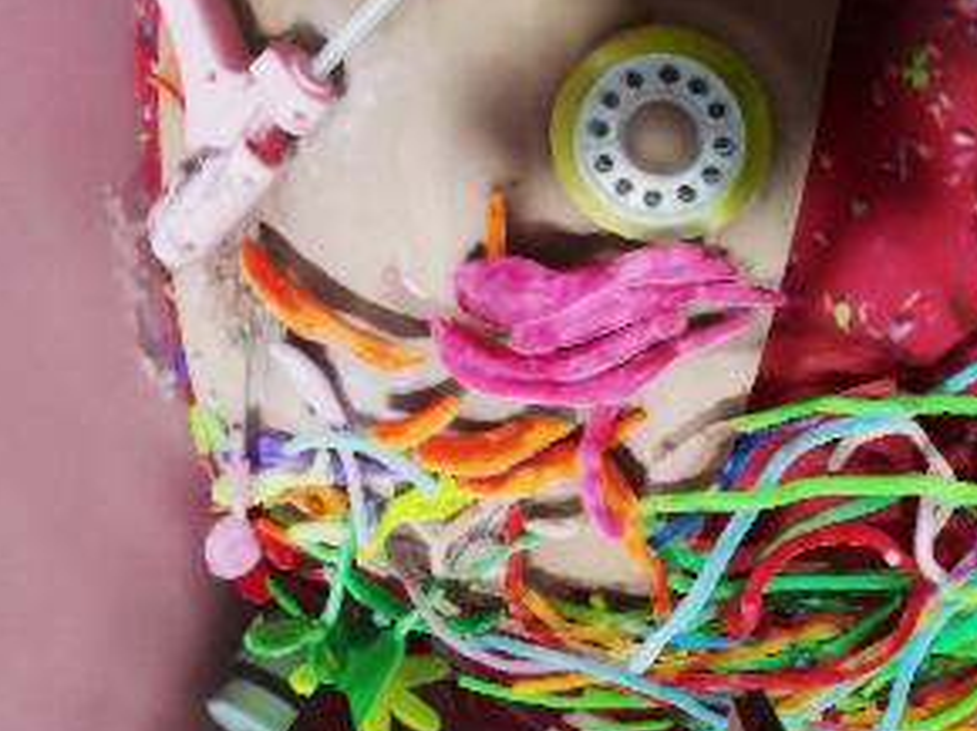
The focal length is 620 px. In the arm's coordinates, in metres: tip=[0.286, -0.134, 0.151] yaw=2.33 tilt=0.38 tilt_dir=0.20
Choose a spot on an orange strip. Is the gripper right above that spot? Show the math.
Orange strip: pixel (459, 449)
Going straight down, the gripper lands at: (606, 458)
Error right in the picture ≈ -0.057 m
Error up in the picture ≈ -0.004 m
Picture right, in the arm's axes = (cos(yaw), sin(yaw)) = (cos(2.33), sin(2.33)) = (-0.688, 0.725)
Picture up, in the arm's axes = (-sin(yaw), cos(yaw)) = (-0.725, -0.688)
Move = error right * picture right + error up * picture up = -0.057 * (-0.688, 0.725) + (-0.004) * (-0.725, -0.688) = (0.042, -0.039) m
Goal = tip + move = (0.286, -0.134) + (0.042, -0.039) = (0.328, -0.173) m
Distance to move = sqrt(0.042^2 + (-0.039)^2) = 0.057 m
Lined up (within 0.02 m)? 0.057 >= 0.02, so no
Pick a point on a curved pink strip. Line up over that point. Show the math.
Curved pink strip: pixel (601, 355)
Going straight down, the gripper lands at: (606, 458)
Error right in the picture ≈ -0.003 m
Error up in the picture ≈ 0.046 m
Picture right, in the arm's axes = (cos(yaw), sin(yaw)) = (cos(2.33), sin(2.33)) = (-0.688, 0.725)
Picture up, in the arm's axes = (-sin(yaw), cos(yaw)) = (-0.725, -0.688)
Move = error right * picture right + error up * picture up = -0.003 * (-0.688, 0.725) + 0.046 * (-0.725, -0.688) = (-0.031, -0.034) m
Goal = tip + move = (0.286, -0.134) + (-0.031, -0.034) = (0.255, -0.168) m
Distance to move = sqrt((-0.031)^2 + (-0.034)^2) = 0.046 m
Lined up before moving (within 0.02 m)? 0.046 >= 0.02, so no
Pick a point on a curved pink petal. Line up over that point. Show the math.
Curved pink petal: pixel (608, 412)
Going straight down, the gripper lands at: (606, 458)
Error right in the picture ≈ 0.000 m
Error up in the picture ≈ 0.025 m
Picture right, in the arm's axes = (cos(yaw), sin(yaw)) = (cos(2.33), sin(2.33)) = (-0.688, 0.725)
Picture up, in the arm's axes = (-sin(yaw), cos(yaw)) = (-0.725, -0.688)
Move = error right * picture right + error up * picture up = 0.000 * (-0.688, 0.725) + 0.025 * (-0.725, -0.688) = (-0.018, -0.017) m
Goal = tip + move = (0.286, -0.134) + (-0.018, -0.017) = (0.268, -0.151) m
Distance to move = sqrt((-0.018)^2 + (-0.017)^2) = 0.025 m
Lined up before moving (within 0.02 m)? 0.025 >= 0.02, so no
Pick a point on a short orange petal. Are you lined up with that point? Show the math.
Short orange petal: pixel (392, 436)
Going straight down, the gripper lands at: (606, 458)
Error right in the picture ≈ -0.084 m
Error up in the picture ≈ 0.001 m
Picture right, in the arm's axes = (cos(yaw), sin(yaw)) = (cos(2.33), sin(2.33)) = (-0.688, 0.725)
Picture up, in the arm's axes = (-sin(yaw), cos(yaw)) = (-0.725, -0.688)
Move = error right * picture right + error up * picture up = -0.084 * (-0.688, 0.725) + 0.001 * (-0.725, -0.688) = (0.057, -0.062) m
Goal = tip + move = (0.286, -0.134) + (0.057, -0.062) = (0.343, -0.196) m
Distance to move = sqrt(0.057^2 + (-0.062)^2) = 0.084 m
Lined up (within 0.02 m)? 0.084 >= 0.02, so no
